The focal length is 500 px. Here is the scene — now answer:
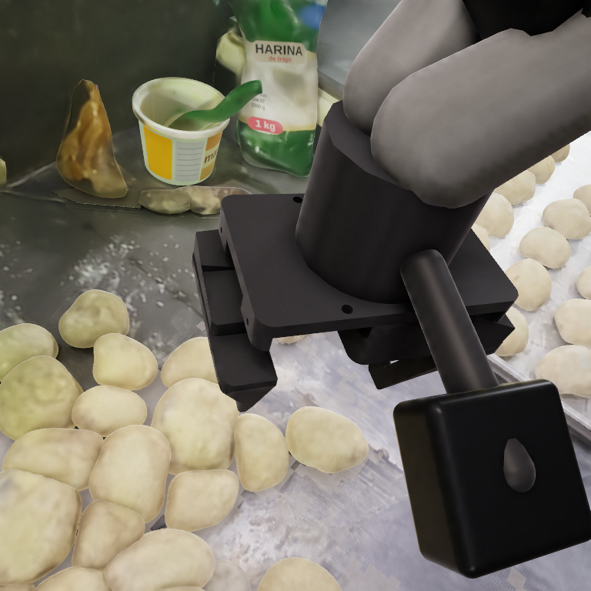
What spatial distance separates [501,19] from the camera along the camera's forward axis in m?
0.12

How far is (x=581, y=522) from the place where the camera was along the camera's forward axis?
0.12 metres

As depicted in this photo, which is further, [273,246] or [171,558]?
[171,558]

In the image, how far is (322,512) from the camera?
1.434ft

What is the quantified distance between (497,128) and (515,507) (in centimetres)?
9.1

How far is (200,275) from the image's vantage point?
0.19 metres

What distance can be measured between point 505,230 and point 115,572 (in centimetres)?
59.6

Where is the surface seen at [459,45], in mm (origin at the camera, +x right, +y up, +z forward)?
(45, 68, 136)

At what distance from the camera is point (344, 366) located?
53.6 cm

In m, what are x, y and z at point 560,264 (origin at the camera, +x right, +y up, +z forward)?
(0.350, 0.041, 0.655)

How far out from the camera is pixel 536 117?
0.11 meters

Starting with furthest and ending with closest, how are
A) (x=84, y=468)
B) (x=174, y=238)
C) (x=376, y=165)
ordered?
(x=174, y=238), (x=84, y=468), (x=376, y=165)

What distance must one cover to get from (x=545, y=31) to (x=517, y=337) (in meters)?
0.47

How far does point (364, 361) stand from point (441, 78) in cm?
9.8

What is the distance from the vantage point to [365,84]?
0.14 m

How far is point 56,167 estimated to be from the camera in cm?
62.6

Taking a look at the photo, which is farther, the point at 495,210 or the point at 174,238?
the point at 495,210
